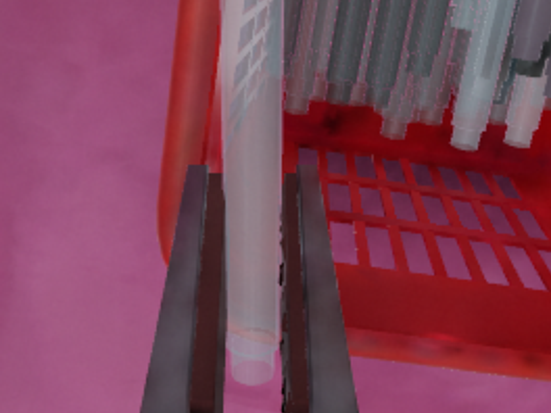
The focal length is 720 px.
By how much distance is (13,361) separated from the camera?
10.77 inches

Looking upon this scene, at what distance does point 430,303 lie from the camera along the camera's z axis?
175 mm

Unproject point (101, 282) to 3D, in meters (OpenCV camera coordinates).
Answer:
(-0.063, 0.027, 0.263)

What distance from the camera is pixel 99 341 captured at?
0.271 meters

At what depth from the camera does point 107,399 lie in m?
0.281

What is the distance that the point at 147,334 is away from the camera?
0.271 m

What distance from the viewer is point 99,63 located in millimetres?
233

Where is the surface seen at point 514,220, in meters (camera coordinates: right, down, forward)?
(0.070, 0.003, 0.215)

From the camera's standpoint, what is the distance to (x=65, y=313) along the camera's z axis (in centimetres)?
26.7

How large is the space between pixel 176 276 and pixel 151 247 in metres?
0.157

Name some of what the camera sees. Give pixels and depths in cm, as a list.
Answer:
- loose pen barrel [382,38]: 19.9 cm

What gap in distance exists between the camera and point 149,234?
0.841 ft
